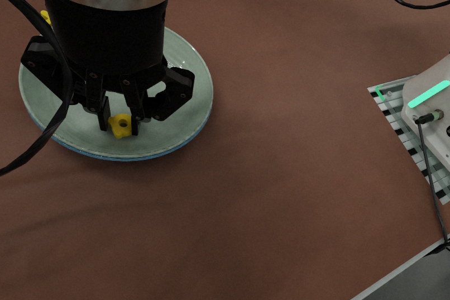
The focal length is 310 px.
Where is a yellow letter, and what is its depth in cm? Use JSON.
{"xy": [127, 132], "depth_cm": 34.1}
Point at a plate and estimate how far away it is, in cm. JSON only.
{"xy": [61, 142], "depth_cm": 30.0}
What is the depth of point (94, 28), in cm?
19.1
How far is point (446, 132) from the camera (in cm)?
51.1
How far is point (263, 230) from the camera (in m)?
0.37
